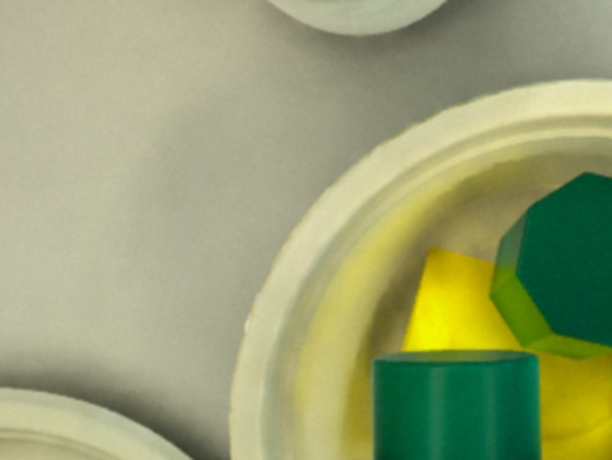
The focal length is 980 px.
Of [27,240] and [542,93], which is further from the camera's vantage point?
[27,240]

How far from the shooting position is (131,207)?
0.272 meters

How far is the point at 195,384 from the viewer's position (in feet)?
0.911

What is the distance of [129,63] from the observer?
0.876 ft

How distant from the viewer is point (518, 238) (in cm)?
22.0

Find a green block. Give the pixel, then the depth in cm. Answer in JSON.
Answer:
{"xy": [596, 248], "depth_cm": 21.2}

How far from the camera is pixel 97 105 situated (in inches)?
10.61

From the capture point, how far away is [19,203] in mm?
275

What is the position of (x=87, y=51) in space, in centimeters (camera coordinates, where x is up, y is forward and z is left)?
(4.7, 26.8, 5.7)

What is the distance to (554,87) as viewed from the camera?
198 millimetres

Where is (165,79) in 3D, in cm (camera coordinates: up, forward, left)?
(4.0, 26.7, 3.7)

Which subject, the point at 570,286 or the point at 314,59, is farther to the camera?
the point at 314,59

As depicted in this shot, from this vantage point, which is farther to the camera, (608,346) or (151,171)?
(151,171)

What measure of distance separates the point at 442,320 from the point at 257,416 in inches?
2.42

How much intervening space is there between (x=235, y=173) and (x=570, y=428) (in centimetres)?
11.1

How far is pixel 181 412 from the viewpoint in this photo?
27.9 cm

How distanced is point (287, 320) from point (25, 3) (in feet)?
0.388

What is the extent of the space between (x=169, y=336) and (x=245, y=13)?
0.090 metres
